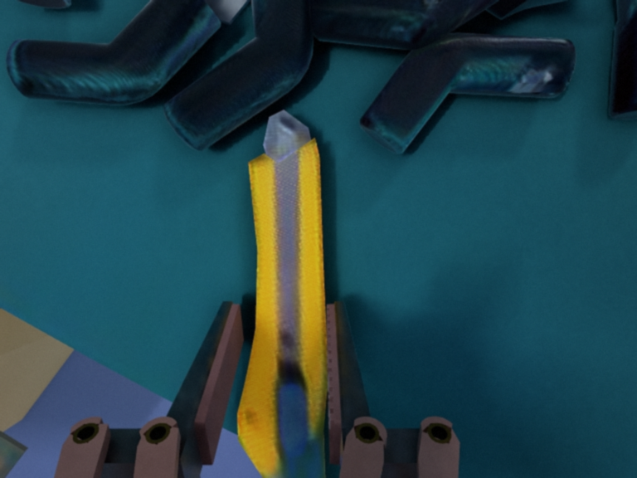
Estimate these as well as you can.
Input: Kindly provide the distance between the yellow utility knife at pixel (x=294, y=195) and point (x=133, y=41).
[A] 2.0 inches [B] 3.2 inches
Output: [B] 3.2 inches
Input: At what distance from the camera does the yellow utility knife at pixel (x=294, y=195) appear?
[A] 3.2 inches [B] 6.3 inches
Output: [B] 6.3 inches
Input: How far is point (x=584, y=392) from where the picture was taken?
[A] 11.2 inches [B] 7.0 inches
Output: [B] 7.0 inches
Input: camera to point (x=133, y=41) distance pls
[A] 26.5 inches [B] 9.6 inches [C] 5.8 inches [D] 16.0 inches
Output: [C] 5.8 inches
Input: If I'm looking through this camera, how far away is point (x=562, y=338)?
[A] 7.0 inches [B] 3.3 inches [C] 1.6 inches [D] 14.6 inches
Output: [A] 7.0 inches
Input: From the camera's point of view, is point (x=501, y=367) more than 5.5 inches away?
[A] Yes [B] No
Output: [A] Yes
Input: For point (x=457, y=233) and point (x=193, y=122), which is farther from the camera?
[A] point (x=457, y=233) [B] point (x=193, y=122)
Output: [A] point (x=457, y=233)
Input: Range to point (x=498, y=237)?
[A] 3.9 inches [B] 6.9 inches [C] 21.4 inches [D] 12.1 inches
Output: [B] 6.9 inches
